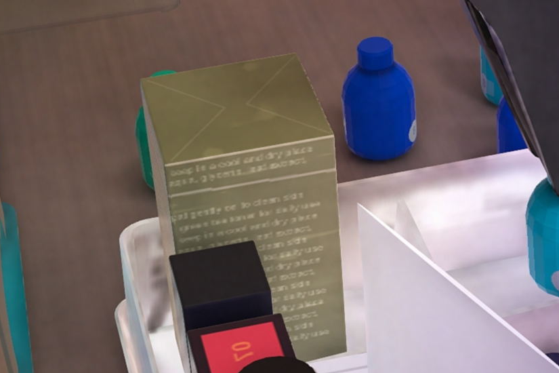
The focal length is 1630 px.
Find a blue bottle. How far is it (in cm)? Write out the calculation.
Location: (381, 106)
Edge pixels: (342, 113), (415, 107)
Size in the image = √((415 - 342)² + (113 - 107)²) = 73 px
Physical size ≈ 2.6 cm
Distance = focal length · physical size / size in the image = 1630 · 2.6 / 73 = 58.1 cm
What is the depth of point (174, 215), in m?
0.426
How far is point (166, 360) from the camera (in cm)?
49.9
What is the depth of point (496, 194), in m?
0.519
